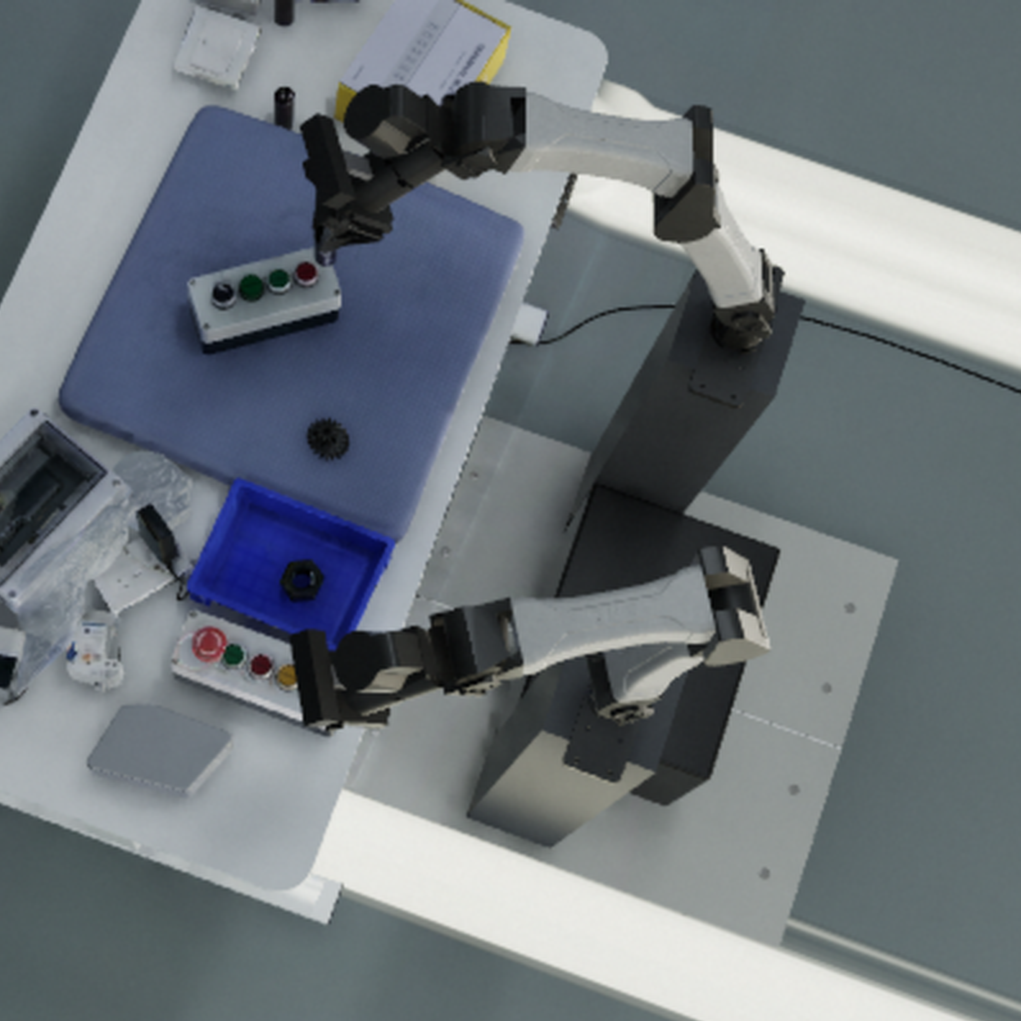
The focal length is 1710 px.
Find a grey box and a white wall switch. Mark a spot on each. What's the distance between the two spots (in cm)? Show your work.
Grey box: at (185, 750), depth ~ 191.4 cm
White wall switch: at (198, 52), depth ~ 217.9 cm
Gap in the image plane ~ 86.9 cm
Depth gap = 217.9 - 191.4 = 26.5 cm
Straight-line distance = sqrt(gap in the image plane**2 + depth gap**2) = sqrt(86.9**2 + 26.5**2) = 90.9 cm
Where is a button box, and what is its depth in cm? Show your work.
Pixel: (255, 298)
Opposite edges: (192, 318), (338, 280)
Apparent span = sqrt((338 - 192)**2 + (318 - 280)**2) = 151 px
Real span ~ 17.7 cm
Depth = focal length * real span / apparent span = 1710 * 17.7 / 151 = 200.4 cm
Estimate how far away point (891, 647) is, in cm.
278.1
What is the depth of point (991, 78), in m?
3.06
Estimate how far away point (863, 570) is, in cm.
280.4
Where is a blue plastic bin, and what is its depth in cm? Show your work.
Pixel: (232, 565)
Opposite edges: (208, 536), (369, 600)
Apparent span = sqrt((369 - 208)**2 + (600 - 536)**2) = 173 px
Real span ~ 20.1 cm
Depth = focal length * real span / apparent span = 1710 * 20.1 / 173 = 198.7 cm
